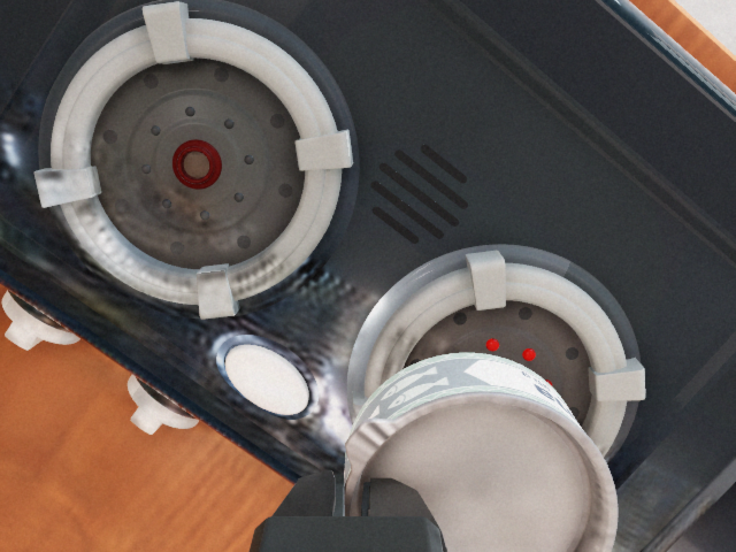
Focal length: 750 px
The z-distance from the camera to the spot at pixel (2,198) is 0.217 metres.
From the lens, the spot at pixel (508,316) is about 0.226 metres away.
From the lens, the spot at pixel (723,360) is about 0.230 metres away.
The camera depth at the spot at pixel (662,215) is 0.221 metres.
From the viewpoint, the spot at pixel (25,363) is farther than the spot at pixel (288,375) by approximately 0.045 metres.
